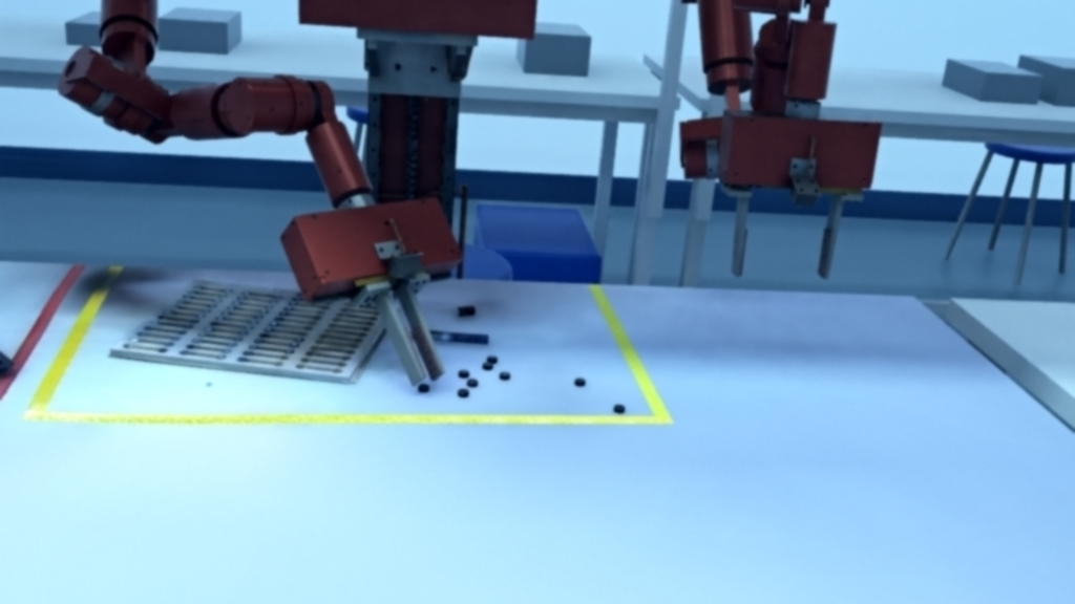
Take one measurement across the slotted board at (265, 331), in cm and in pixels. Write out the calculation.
True span ≈ 24.6 cm
Endpoints: (148, 318), (379, 344)
Span in pixels = √((379 - 148)² + (344 - 318)²) = 232 px
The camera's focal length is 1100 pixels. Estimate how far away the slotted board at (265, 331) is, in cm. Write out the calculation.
Distance = focal length · true span / span in pixels = 1100 · 24.6 / 232 = 116.6 cm
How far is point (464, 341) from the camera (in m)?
1.170
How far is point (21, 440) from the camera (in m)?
0.911
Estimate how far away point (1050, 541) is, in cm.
89.0
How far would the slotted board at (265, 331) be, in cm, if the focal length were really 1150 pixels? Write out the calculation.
Distance = focal length · true span / span in pixels = 1150 · 24.6 / 232 = 121.9 cm
